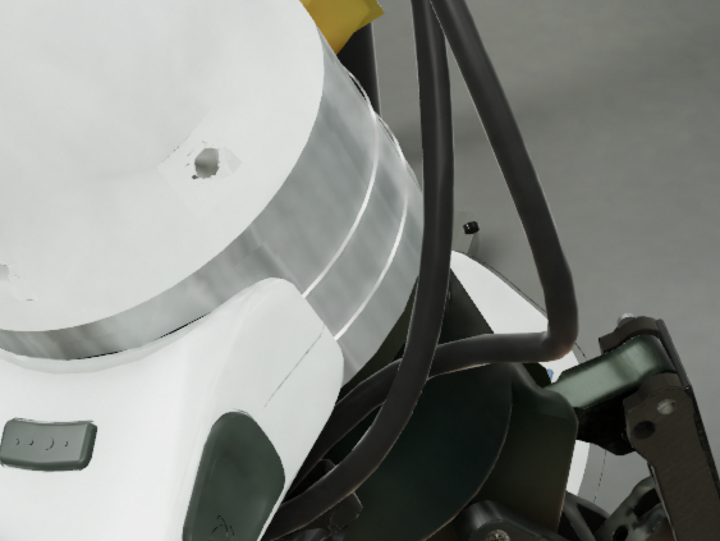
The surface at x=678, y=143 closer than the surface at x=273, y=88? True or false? false
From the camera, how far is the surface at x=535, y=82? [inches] approximately 63.1 inches
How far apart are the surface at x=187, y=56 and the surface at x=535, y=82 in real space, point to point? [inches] approximately 41.1 inches
